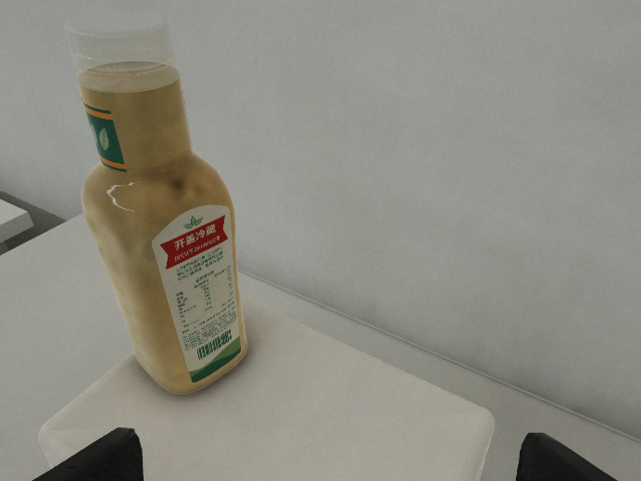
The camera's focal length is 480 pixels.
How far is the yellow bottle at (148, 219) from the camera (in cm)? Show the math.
Physical size ≈ 7.3 cm
Endpoints: (93, 240), (228, 191)
Apparent size = √((228 - 93)² + (240 - 191)²) = 144 px
Depth = focal length · physical size / apparent size = 480 · 7.3 / 144 = 24.3 cm
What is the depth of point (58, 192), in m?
0.722
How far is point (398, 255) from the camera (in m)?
0.469
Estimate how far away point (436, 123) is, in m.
0.377
